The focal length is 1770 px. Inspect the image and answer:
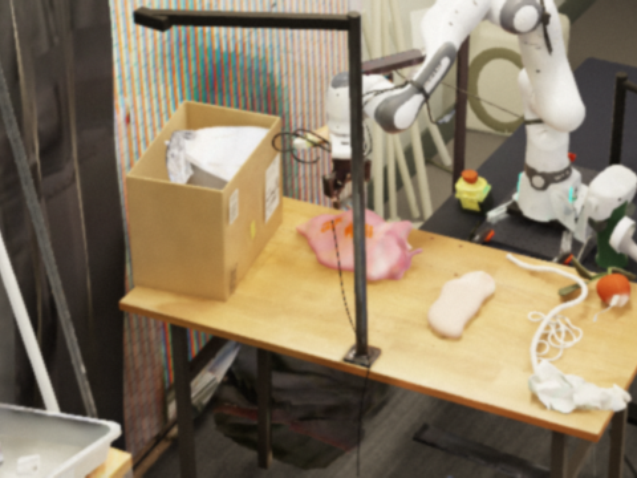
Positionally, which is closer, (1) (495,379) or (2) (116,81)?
(1) (495,379)

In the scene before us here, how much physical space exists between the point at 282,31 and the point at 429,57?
1.118m

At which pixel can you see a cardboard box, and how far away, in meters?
(211,258), 4.216 meters

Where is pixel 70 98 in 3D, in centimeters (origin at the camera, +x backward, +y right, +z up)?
(-420.9, -58.9, 33.3)

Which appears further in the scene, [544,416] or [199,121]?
[199,121]

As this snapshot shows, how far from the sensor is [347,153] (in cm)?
420.9

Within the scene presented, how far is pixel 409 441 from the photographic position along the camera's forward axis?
5180 mm

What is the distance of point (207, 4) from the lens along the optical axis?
482.0 cm

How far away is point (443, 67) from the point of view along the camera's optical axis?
165.58 inches

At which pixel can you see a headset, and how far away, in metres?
(605,189), 4.459 metres

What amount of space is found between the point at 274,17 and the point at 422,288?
0.966 meters

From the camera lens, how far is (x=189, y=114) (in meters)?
4.503

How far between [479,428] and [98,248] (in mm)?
1394

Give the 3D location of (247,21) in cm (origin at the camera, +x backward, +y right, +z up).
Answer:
(-362.3, -14.5, 44.4)

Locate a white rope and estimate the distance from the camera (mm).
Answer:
[552,312], 4125 mm

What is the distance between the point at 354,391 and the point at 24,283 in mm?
1374

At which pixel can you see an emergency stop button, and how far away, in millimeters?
(474,189), 4776 millimeters

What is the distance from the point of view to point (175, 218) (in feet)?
13.743

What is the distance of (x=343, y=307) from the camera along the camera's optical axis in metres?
4.251

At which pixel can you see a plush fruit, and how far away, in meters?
[617,282], 4.194 meters

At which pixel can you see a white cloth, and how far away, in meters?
(555, 396), 3.910 meters

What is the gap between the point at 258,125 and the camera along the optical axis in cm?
443.7

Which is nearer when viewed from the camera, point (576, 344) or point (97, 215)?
point (576, 344)
